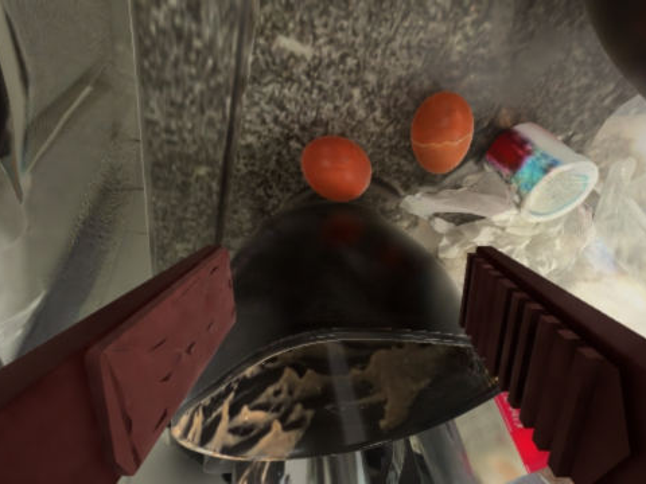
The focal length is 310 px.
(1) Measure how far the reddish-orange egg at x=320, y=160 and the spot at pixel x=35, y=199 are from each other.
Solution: It's about 0.712 meters.
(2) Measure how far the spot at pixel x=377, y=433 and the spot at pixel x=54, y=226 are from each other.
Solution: It's about 0.728 meters.
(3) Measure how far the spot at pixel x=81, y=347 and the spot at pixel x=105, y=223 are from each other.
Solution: It's about 1.040 meters.
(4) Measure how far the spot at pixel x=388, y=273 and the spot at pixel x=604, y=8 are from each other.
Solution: It's about 0.147 meters.
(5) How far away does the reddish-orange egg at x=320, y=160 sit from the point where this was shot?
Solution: The depth is 0.209 meters.
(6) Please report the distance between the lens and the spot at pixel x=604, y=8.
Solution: It's 0.122 meters away.
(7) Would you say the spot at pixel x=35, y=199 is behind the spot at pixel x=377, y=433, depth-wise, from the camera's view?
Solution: yes
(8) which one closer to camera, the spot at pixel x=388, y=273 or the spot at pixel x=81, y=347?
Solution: the spot at pixel x=81, y=347
